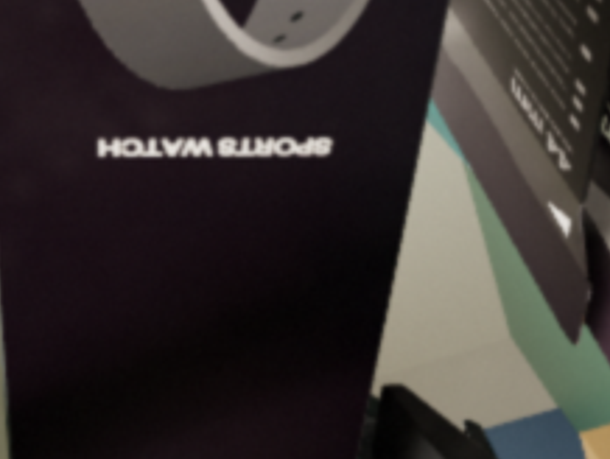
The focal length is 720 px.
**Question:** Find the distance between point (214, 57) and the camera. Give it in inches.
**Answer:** 2.3 inches.

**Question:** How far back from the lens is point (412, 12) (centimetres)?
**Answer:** 6.2 centimetres.

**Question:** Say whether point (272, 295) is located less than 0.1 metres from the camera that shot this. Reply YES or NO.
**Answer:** YES

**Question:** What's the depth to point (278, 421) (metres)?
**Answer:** Roughly 0.083 metres.

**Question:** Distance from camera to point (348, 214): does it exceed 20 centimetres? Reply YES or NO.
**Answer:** NO

